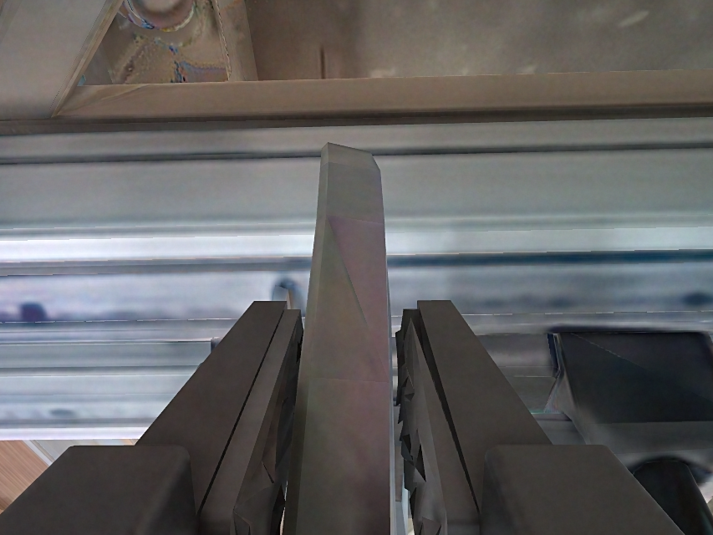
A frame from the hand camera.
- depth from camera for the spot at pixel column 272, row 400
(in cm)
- 4.8 cm
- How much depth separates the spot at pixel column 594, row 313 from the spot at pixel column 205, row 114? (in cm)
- 6.9 cm
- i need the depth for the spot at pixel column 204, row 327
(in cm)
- 16.2 cm
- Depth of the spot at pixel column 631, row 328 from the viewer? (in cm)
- 15.9 cm
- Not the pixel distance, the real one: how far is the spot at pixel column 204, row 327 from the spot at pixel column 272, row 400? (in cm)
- 12.1 cm
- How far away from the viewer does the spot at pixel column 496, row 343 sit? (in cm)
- 15.9 cm
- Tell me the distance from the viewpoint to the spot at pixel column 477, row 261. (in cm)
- 15.6 cm
